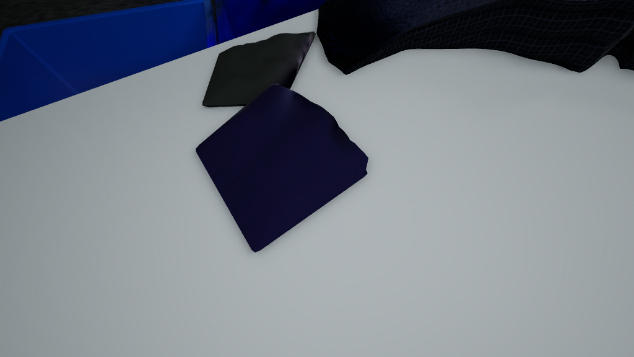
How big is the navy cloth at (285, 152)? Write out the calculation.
Physical size ≈ 17.3 cm
Endpoints: (222, 198), (334, 118)
Size in pixels = √((334 − 222)² + (198 − 118)²) = 138 px
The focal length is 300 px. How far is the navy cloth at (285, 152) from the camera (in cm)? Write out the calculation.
Distance = focal length × physical size ÷ size in pixels = 300 × 17.3 ÷ 138 = 37.6 cm
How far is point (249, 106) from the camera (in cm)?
40.8
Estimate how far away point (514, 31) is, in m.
0.446
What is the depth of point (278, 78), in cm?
43.4
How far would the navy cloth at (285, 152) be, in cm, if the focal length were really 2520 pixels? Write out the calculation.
Distance = focal length × physical size ÷ size in pixels = 2520 × 17.3 ÷ 138 = 315.9 cm
